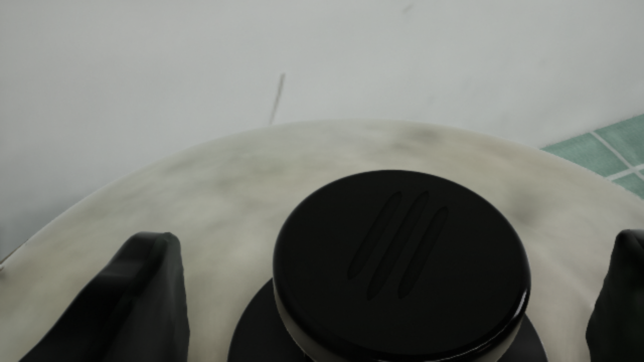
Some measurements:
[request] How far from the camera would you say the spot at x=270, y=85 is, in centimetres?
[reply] Roughly 30.6 cm from the viewpoint.
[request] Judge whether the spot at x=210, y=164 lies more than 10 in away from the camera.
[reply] no
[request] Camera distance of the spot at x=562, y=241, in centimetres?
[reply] Depth: 14.4 cm.
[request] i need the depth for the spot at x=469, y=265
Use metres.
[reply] 0.095 m from the camera.
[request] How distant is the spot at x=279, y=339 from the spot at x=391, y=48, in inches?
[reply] It's about 9.0 in.
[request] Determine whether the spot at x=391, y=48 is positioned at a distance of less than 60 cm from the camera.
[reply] yes
